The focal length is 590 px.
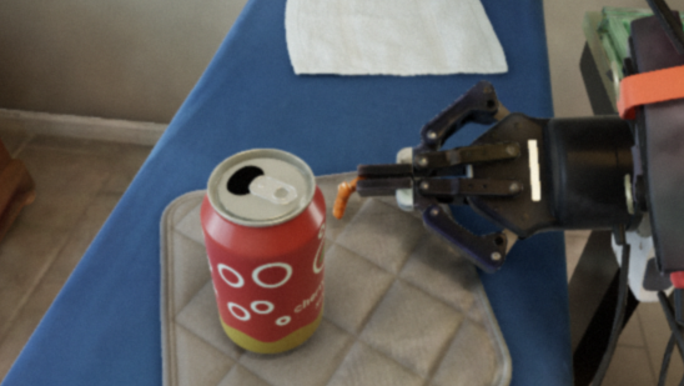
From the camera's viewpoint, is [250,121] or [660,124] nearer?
[660,124]

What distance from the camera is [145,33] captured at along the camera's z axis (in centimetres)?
159.7

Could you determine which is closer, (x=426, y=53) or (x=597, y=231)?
(x=426, y=53)

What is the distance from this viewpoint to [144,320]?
0.388 m

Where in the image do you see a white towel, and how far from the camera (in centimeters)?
(451, 35), 63.8 centimeters

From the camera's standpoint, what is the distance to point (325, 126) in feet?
1.736

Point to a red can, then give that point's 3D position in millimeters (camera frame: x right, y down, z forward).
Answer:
[266, 251], at (-36, 28, 284)

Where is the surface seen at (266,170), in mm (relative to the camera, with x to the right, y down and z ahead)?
(-39, -12, 305)

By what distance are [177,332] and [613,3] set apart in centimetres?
133.1

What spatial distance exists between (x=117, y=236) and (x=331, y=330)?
0.581 ft

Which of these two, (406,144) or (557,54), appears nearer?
(406,144)

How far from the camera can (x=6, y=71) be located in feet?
5.782

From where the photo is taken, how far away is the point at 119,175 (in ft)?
5.915

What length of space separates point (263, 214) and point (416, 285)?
155 millimetres

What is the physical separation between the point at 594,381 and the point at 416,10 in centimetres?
46.2

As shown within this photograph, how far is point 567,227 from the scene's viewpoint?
1.216 ft

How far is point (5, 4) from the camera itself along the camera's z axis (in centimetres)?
159.8

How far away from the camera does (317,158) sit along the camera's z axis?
500 mm

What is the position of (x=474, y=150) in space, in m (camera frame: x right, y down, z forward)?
(0.086, -0.027, 0.379)
